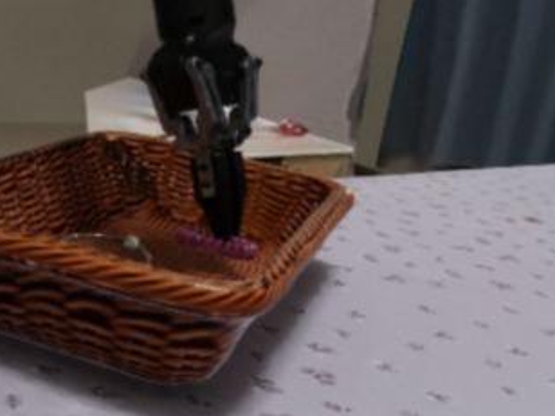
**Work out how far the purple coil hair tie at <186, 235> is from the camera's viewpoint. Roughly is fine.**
55 centimeters.

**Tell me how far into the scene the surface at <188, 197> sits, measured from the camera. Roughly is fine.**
66 centimeters.

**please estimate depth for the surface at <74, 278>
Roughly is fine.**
39 centimeters.

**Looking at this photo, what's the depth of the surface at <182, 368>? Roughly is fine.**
41 centimeters.

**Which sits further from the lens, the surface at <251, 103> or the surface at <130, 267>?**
The surface at <251, 103>.

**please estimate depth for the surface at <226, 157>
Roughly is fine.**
57 centimeters.

